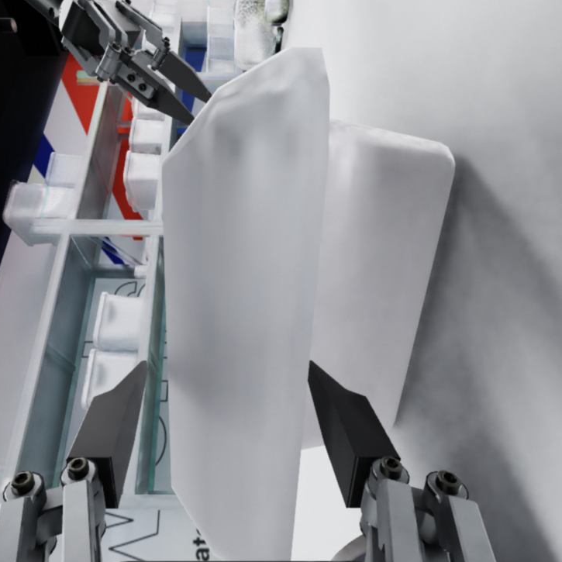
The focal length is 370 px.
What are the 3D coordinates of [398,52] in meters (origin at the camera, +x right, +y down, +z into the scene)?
(0.070, -0.147, 0.259)

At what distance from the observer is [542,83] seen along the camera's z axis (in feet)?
0.505

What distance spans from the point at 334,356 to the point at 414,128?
14.3 centimetres

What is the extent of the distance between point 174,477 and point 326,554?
0.310 metres

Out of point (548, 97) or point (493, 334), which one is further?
point (493, 334)

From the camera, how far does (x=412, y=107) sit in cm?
24.2

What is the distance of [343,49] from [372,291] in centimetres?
27.4

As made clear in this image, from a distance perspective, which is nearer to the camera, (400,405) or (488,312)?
(488,312)

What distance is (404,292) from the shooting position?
0.692 feet

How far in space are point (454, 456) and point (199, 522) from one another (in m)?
0.125

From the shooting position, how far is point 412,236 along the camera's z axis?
0.199 meters

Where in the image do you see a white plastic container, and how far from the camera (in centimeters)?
(243, 278), 11.6 centimeters

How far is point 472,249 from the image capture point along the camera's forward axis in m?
0.188

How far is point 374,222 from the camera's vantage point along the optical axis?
189 mm

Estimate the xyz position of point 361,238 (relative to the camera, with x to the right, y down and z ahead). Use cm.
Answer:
(3.5, -2.1, 18.9)

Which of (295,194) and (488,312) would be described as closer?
(295,194)

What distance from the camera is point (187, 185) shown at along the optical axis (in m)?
0.120

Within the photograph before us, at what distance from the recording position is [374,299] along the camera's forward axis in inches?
8.11
